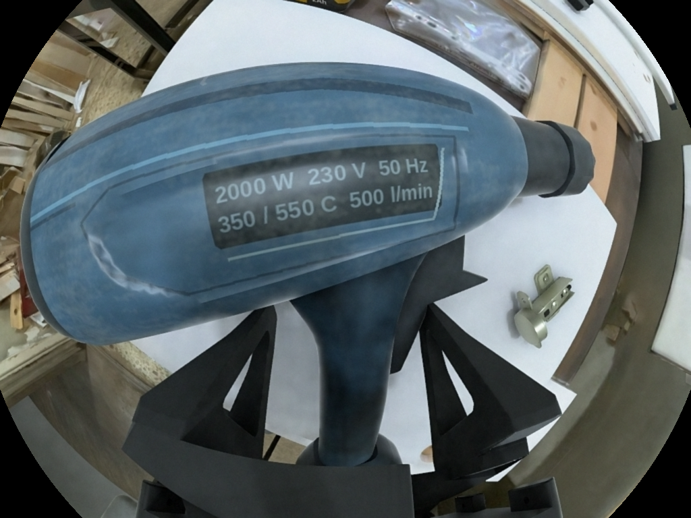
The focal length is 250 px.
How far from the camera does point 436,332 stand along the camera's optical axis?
0.312 ft

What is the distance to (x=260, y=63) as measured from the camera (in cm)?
14.1

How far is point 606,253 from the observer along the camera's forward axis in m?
0.17

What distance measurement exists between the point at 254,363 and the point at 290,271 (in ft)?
0.20

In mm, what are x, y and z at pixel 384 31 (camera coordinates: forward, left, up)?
(140, -31, 177)

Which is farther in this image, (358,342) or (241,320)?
(241,320)

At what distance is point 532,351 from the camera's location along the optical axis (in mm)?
182

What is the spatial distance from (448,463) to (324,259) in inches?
3.57

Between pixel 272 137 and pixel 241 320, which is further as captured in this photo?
pixel 241 320

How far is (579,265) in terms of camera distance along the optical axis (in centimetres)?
17.2

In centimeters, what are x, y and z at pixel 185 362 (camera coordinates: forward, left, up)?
(17.2, 13.4, -8.7)

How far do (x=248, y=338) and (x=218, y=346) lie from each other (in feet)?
0.04

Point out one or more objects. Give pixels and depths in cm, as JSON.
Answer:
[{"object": "clear plastic bag", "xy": [461, 34], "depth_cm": 15.7}, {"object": "metal hinge", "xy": [547, 303], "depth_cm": 15.6}]

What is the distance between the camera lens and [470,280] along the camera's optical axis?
0.11 m

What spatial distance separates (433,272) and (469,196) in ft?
0.14

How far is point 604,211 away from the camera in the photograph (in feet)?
0.54

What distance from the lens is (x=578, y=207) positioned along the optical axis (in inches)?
6.47

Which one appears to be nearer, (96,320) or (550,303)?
(96,320)
